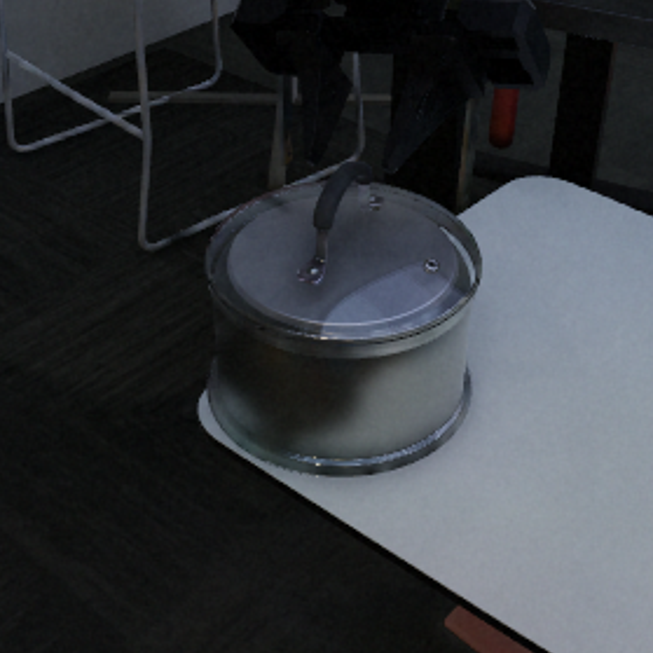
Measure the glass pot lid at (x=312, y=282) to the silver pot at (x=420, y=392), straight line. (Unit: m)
0.092 m
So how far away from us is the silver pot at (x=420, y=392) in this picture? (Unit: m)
0.626 m
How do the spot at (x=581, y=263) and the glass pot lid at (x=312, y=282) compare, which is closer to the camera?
The glass pot lid at (x=312, y=282)
